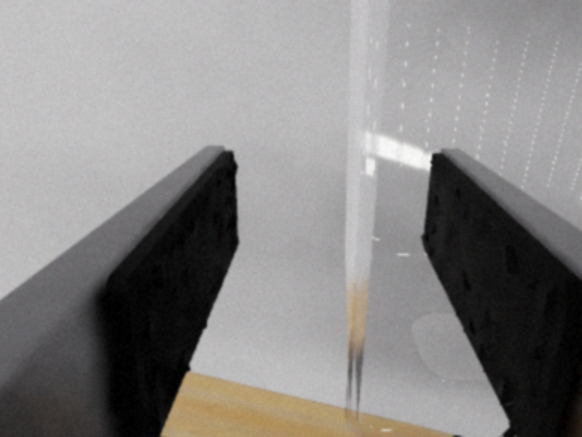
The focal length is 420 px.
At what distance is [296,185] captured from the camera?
162 mm

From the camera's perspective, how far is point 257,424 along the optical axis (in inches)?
11.40

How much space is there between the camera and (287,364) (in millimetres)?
221

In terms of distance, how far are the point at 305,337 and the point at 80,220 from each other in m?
0.112

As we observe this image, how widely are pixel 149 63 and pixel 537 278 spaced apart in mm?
133

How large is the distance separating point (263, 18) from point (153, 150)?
6.3 centimetres

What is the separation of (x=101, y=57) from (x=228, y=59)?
4.2cm

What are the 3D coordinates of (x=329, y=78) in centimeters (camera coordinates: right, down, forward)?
(1.4, -4.8, 13.8)

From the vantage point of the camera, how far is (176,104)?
147 mm

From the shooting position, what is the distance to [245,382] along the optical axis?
23.1cm

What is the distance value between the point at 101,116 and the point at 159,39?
3.7 cm

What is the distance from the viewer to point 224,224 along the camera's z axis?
8.1 cm

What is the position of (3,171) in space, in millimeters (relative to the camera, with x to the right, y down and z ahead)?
(-107, -19, 168)

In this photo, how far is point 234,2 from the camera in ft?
0.415

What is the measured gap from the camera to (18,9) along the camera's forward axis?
13.3 cm

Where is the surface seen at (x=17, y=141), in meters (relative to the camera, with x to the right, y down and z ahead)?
(-0.099, -0.029, 0.160)

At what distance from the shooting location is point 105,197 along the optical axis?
17.1cm

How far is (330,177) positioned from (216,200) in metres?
0.090
